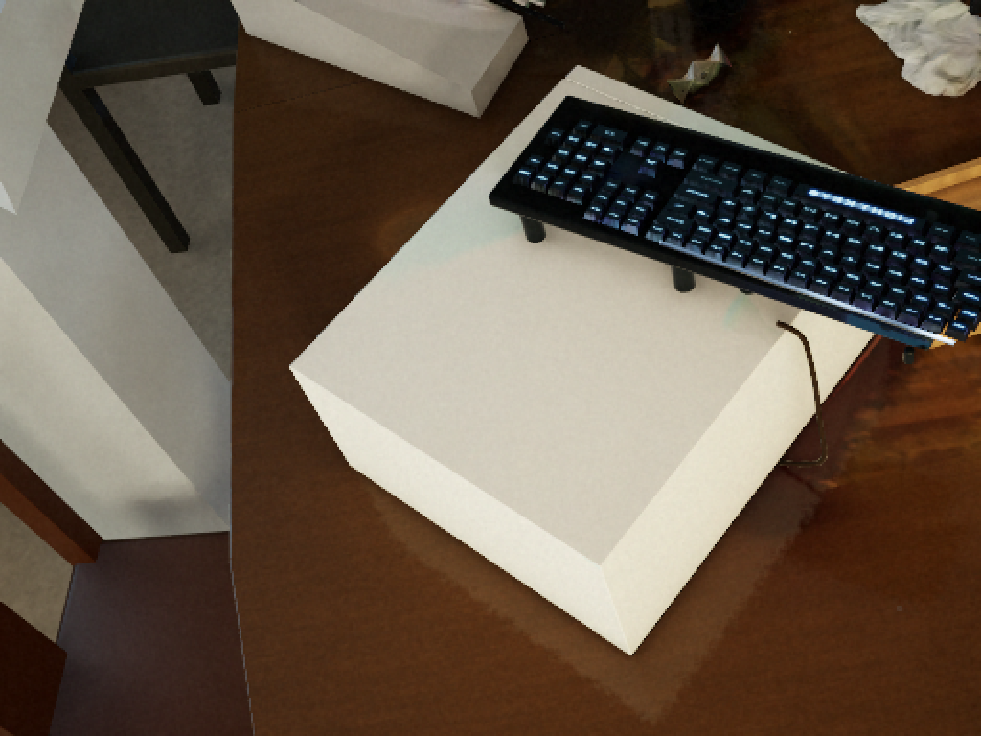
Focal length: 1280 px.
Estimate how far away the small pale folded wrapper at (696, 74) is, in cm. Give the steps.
Physical size ≈ 7.4 cm
Edges: (672, 93), (725, 53)
Apparent size = √((725 - 672)² + (93 - 53)²) = 66 px
Depth = focal length · physical size / apparent size = 1280 · 7.4 / 66 = 143.5 cm
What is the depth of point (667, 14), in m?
1.462
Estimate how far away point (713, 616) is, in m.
1.050
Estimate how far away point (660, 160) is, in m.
1.027
